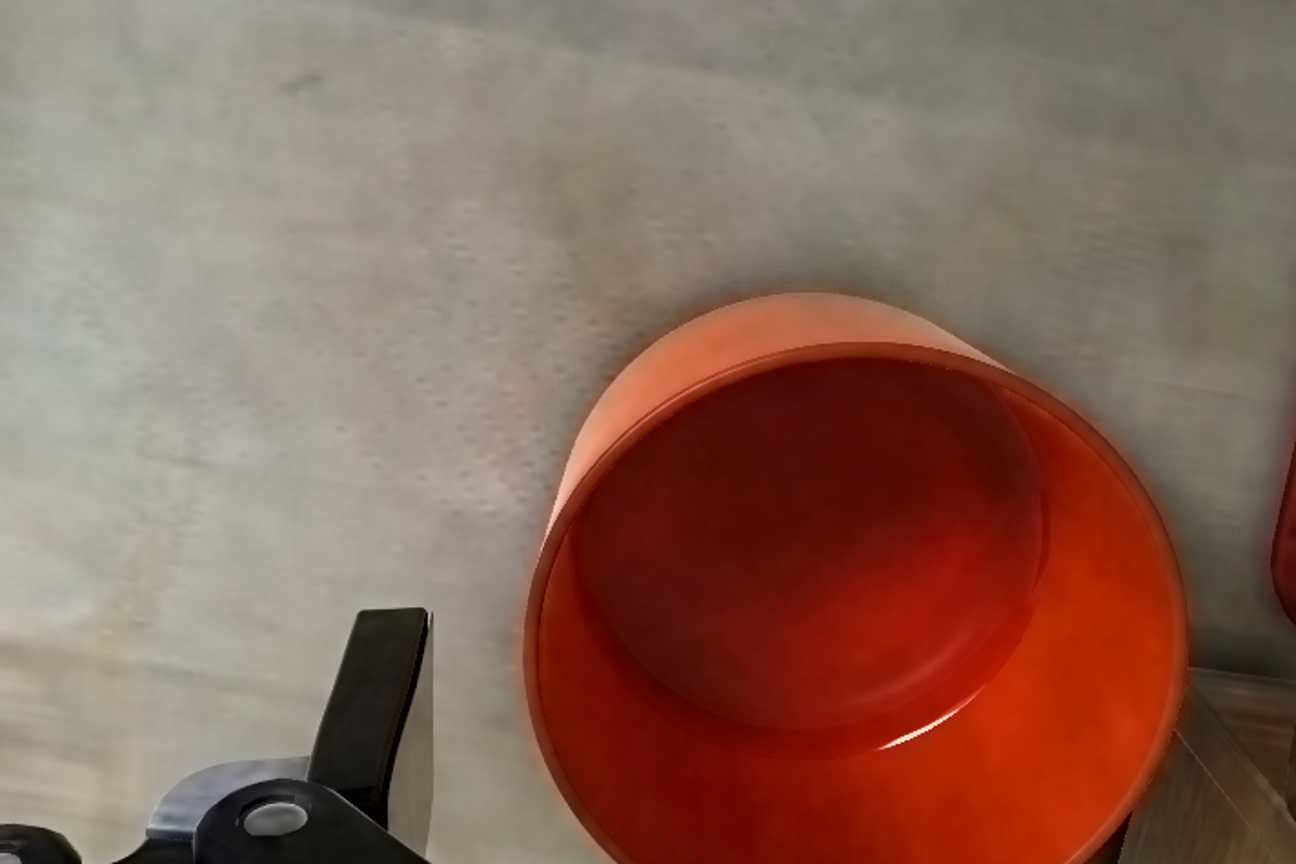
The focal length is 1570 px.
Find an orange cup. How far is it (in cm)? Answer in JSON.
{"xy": [785, 593], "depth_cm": 21.4}
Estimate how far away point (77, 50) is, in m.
0.210
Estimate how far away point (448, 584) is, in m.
0.228
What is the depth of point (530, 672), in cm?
17.5
